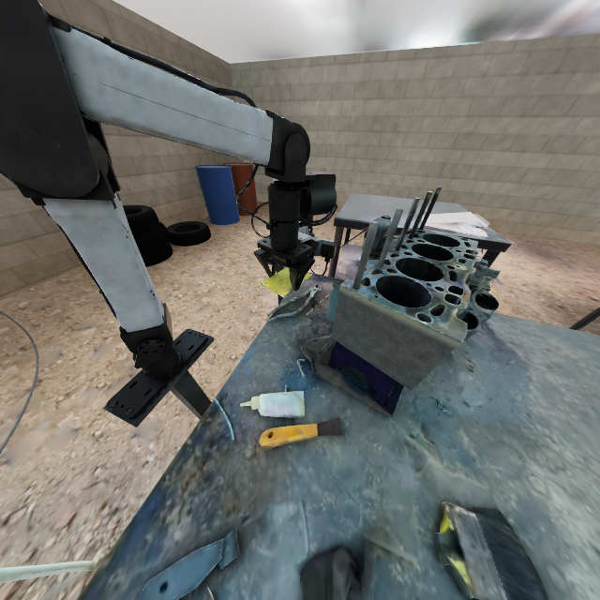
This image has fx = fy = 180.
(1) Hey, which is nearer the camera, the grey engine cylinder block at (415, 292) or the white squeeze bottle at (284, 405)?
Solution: The grey engine cylinder block.
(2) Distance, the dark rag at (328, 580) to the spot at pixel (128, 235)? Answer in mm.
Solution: 488 mm.
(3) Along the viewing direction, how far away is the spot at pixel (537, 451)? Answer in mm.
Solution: 320 mm.
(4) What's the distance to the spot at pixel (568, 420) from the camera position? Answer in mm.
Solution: 359 mm.
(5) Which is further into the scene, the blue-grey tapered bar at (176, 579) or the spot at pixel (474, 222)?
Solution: The spot at pixel (474, 222).
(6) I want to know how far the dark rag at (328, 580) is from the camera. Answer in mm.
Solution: 211 mm.
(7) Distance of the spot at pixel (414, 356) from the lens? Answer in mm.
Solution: 249 mm.
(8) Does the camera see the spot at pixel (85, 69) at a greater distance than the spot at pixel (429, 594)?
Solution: No.
